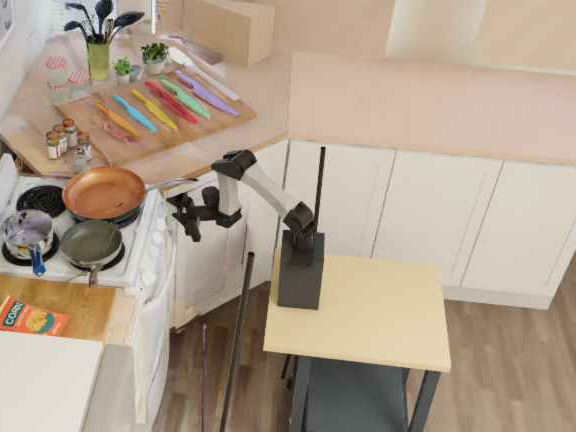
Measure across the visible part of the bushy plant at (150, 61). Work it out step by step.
Actual size ~ 13.4 cm
Edges: (148, 73), (154, 44)
Size in the image = sqrt((154 - 148)**2 + (73 - 44)**2) = 30 px
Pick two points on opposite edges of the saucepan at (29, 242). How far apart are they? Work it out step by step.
Actual size ~ 15.3 cm
Edges: (5, 241), (51, 244)
Size in the image = sqrt((51 - 5)**2 + (244 - 241)**2) = 46 px
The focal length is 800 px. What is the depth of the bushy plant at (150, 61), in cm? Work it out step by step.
Distance = focal length * actual size / size in the image = 800 * 13.4 / 30 = 357.3 cm
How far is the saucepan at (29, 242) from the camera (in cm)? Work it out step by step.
Distance = focal length * actual size / size in the image = 800 * 15.3 / 46 = 266.1 cm
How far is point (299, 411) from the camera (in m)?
2.807
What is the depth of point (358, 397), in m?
3.033
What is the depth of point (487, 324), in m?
3.729
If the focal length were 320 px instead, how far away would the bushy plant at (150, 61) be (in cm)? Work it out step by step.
Distance = focal length * actual size / size in the image = 320 * 13.4 / 30 = 142.9 cm
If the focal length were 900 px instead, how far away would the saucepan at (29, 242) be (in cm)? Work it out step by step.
Distance = focal length * actual size / size in the image = 900 * 15.3 / 46 = 299.3 cm
